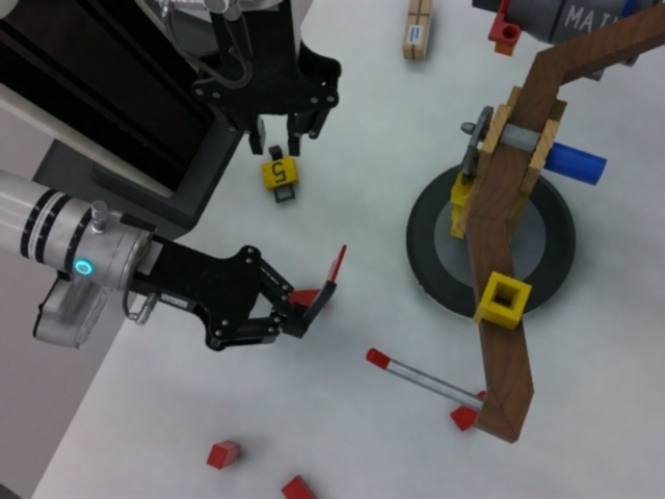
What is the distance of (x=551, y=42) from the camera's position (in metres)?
0.454

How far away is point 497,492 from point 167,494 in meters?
0.332

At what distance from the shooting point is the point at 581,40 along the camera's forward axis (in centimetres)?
37.2

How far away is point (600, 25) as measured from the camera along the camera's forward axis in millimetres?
425

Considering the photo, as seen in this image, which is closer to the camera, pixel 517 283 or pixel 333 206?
pixel 517 283

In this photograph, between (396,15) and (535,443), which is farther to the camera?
(396,15)

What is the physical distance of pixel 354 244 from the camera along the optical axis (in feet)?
2.108

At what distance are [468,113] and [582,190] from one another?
0.141m

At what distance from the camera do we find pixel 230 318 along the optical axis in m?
0.477

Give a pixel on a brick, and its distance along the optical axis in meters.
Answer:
(220, 457), 0.587 meters

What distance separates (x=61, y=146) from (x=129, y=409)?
2.553ft

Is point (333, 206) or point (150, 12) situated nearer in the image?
point (333, 206)

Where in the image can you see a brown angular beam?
(549, 70)

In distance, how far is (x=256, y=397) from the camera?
2.074ft

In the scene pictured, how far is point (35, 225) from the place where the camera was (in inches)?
17.77

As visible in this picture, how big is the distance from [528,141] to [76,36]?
0.635 metres

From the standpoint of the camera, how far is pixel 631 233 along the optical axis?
1.943 feet

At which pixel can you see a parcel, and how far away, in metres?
(419, 26), 0.650 metres

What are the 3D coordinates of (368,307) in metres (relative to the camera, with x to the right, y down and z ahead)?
(0.037, 0.060, 0.628)

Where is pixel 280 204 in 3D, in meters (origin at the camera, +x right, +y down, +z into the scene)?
(-0.058, -0.050, 0.667)
